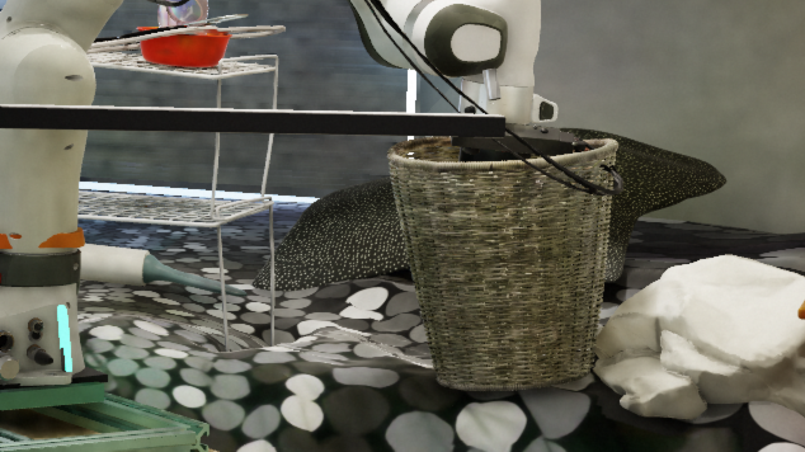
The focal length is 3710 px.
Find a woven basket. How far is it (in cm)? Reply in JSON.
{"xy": [579, 216], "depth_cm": 437.6}
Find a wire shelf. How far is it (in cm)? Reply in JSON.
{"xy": [222, 70], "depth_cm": 472.7}
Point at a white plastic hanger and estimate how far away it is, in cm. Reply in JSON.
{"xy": [211, 29], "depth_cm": 470.4}
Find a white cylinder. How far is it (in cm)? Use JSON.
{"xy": [97, 258], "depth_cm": 502.6}
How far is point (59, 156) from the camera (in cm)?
409.4
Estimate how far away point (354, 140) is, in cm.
598.6
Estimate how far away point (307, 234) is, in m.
5.174
